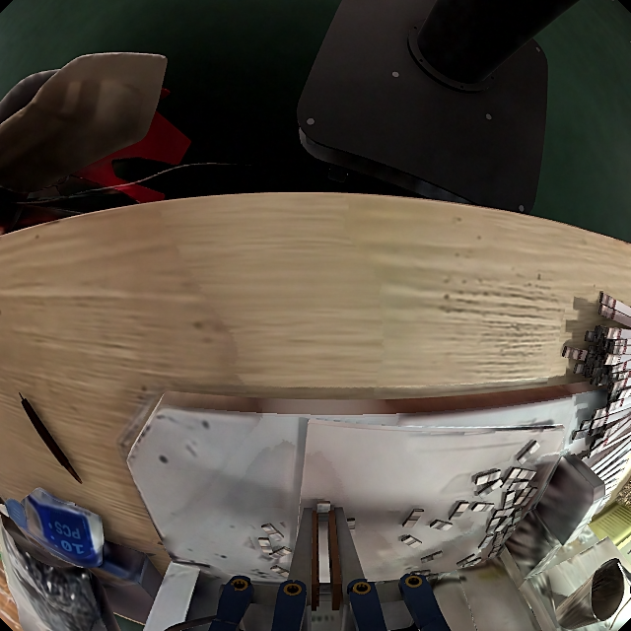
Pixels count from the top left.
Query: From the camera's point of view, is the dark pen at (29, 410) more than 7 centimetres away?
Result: Yes.
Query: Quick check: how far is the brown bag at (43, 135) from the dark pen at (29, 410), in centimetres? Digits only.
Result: 35.2
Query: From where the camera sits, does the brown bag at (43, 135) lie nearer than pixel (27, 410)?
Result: No.
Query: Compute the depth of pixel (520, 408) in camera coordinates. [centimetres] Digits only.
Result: 12.7
